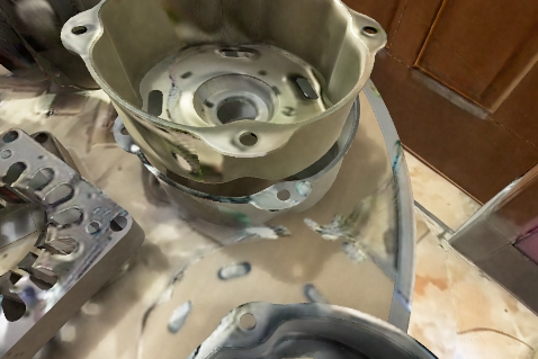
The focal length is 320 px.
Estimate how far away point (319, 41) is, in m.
0.128
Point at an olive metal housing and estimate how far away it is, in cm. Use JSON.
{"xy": [164, 24], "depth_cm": 12.6}
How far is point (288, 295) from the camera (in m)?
0.118
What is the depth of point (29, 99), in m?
0.168
